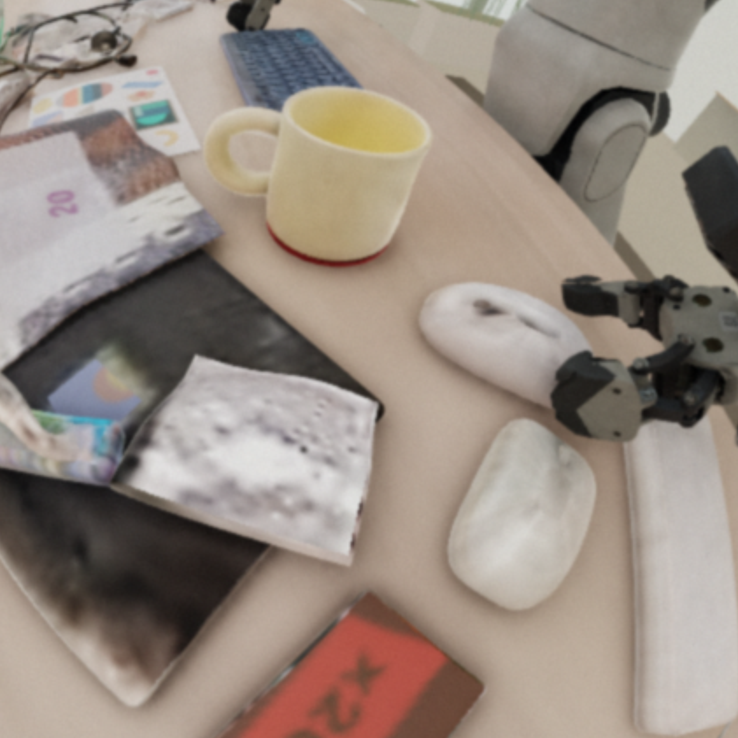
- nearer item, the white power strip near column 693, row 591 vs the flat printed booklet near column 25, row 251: The white power strip
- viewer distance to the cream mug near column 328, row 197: 245 mm
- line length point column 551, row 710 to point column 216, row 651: 170 mm
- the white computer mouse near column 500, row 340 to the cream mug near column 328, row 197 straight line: 129 mm
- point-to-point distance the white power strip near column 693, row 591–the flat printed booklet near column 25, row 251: 461 mm
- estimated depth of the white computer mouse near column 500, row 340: 250 mm
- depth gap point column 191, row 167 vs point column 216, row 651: 160 mm
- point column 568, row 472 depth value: 210 mm
